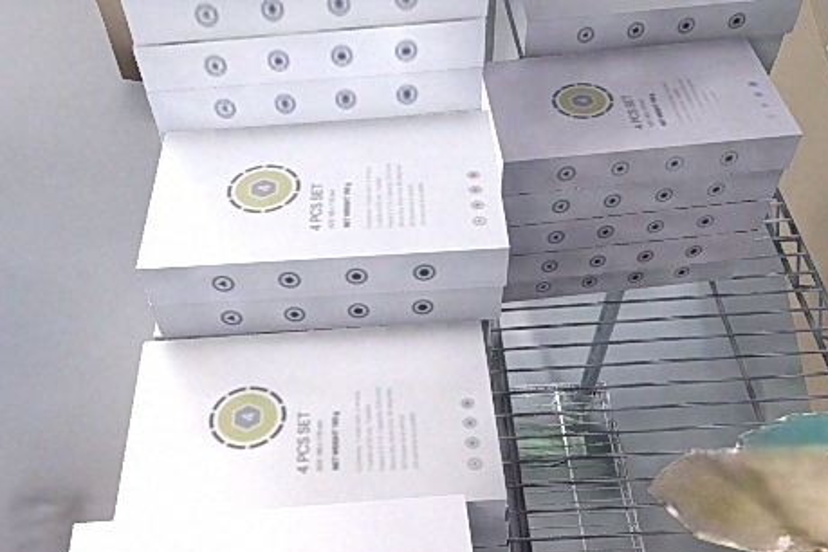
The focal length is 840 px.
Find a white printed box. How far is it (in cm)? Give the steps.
Position in the image: (177, 318)
Opposite edges: (155, 321), (501, 302)
Span in pixels = √((501 − 155)² + (321 − 302)²) = 347 px
Actual span ≈ 19.1 cm
Distance = focal length × actual span / span in pixels = 840 × 19.1 / 347 = 46.2 cm
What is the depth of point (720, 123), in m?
0.554
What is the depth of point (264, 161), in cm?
48.1
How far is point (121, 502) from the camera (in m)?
0.420
